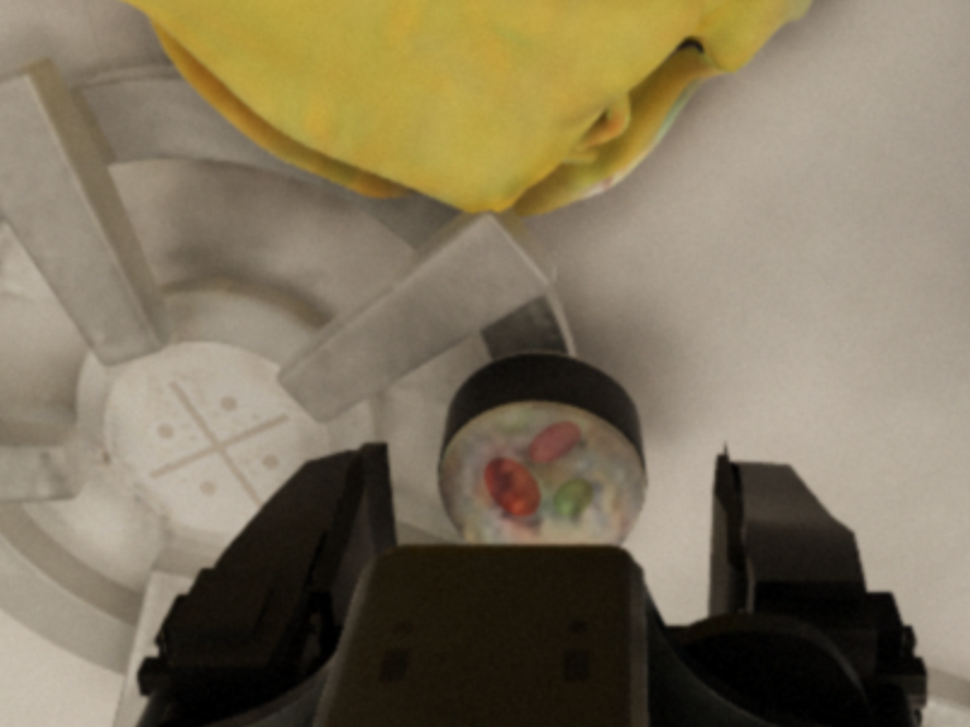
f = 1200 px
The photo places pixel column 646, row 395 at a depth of 9 inches.
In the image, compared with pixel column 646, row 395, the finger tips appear lower.
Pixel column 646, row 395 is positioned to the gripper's right.
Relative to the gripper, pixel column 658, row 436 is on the right.
